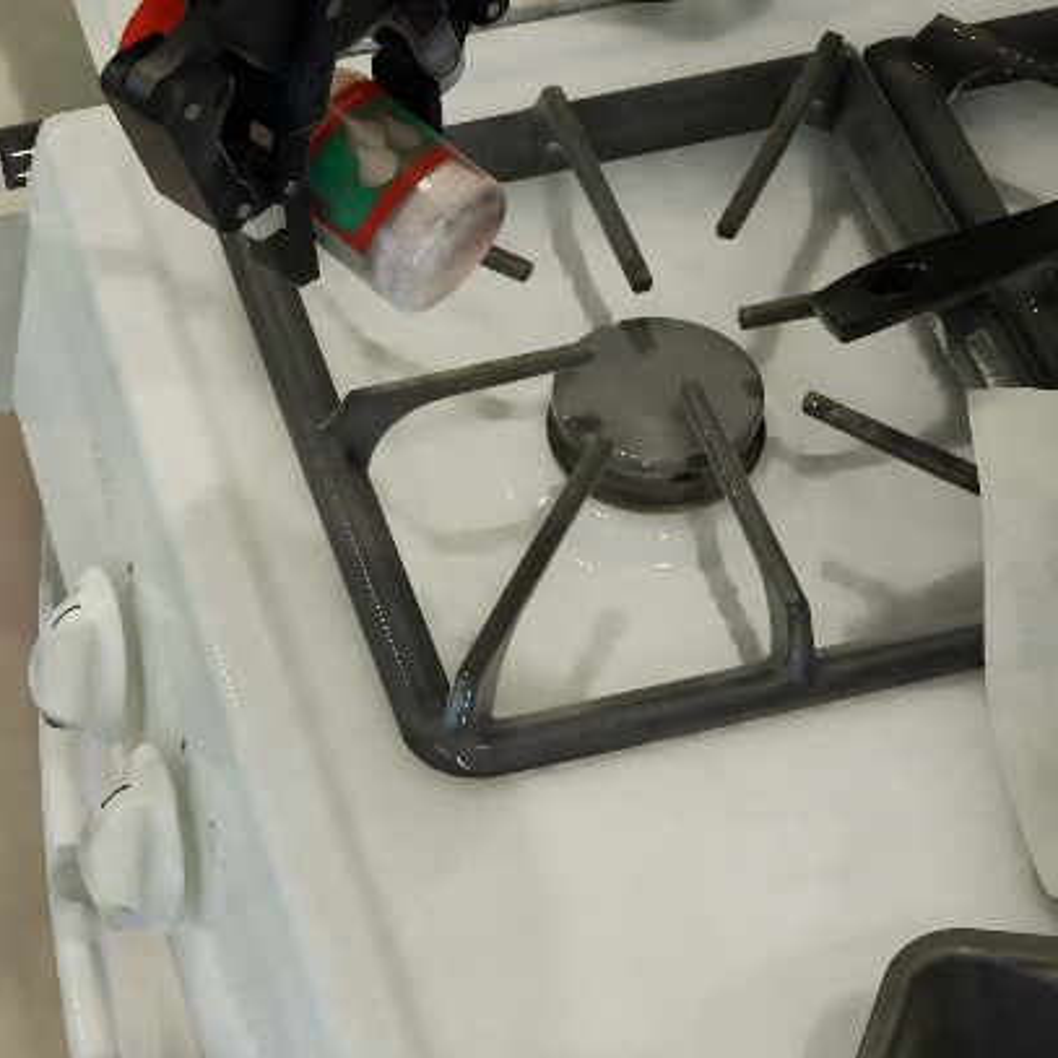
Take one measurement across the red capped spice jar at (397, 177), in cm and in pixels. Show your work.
True size ≈ 4.4 cm
Edge pixels: (332, 257), (434, 132)
Size in pixels = √((434 − 332)² + (257 − 132)²) = 161 px
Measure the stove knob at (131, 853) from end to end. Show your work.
True size ≈ 5.2 cm
Edge pixels: (131, 757), (131, 914)
Size in pixels = 914 − 757 = 157 px
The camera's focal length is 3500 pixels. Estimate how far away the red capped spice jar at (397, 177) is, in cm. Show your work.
Depth = focal length × true size ÷ size in pixels = 3500 × 4.4 ÷ 161 = 95.7 cm
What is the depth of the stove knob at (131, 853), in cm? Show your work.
Depth = focal length × true size ÷ size in pixels = 3500 × 5.2 ÷ 157 = 115.9 cm
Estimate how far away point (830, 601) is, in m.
1.099
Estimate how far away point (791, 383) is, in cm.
115.9
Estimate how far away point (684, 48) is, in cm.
122.3
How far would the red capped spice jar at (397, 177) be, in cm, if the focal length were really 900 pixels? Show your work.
Depth = focal length × true size ÷ size in pixels = 900 × 4.4 ÷ 161 = 24.6 cm
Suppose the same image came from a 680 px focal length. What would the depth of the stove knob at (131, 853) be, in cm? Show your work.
Depth = focal length × true size ÷ size in pixels = 680 × 5.2 ÷ 157 = 22.5 cm
